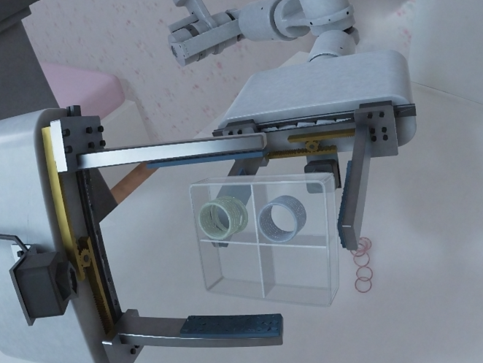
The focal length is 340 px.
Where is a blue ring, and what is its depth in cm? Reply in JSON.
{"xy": [297, 220], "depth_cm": 15.3}
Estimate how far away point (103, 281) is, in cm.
18.4
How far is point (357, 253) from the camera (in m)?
0.393
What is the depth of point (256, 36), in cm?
51.4
